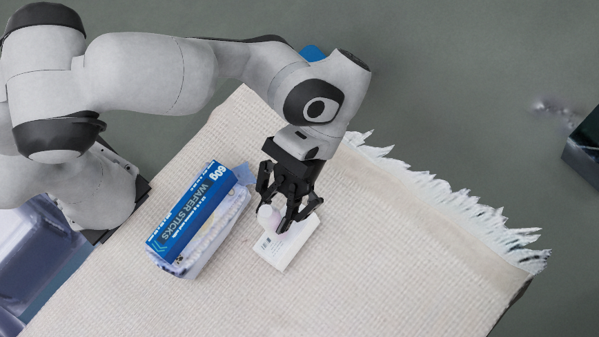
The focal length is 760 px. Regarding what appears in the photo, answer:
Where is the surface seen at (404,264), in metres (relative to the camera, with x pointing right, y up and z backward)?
(0.199, -0.183, -1.459)

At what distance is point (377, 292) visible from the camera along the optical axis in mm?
1450

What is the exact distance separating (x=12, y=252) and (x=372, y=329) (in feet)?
2.534

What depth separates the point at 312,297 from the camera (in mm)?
1469

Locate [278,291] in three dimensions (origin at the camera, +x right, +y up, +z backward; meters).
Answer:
(-0.041, -0.240, -1.485)

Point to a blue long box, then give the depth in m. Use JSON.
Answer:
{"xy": [172, 226], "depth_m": 1.429}

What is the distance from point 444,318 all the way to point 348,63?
51.6cm

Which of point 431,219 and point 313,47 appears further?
point 313,47

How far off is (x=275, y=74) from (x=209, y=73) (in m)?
0.181

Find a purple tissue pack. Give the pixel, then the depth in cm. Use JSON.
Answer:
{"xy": [234, 205], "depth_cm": 147.9}

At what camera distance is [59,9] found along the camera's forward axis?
100.7cm

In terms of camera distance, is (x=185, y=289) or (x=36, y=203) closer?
(x=185, y=289)

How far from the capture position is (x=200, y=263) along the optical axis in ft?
4.897

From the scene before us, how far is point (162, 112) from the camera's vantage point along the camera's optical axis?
3.423ft

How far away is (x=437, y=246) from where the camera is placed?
1459mm

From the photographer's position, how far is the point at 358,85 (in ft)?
4.091

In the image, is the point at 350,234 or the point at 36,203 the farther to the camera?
the point at 36,203

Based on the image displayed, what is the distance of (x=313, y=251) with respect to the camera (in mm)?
1500

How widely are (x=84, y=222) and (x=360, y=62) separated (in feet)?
2.273
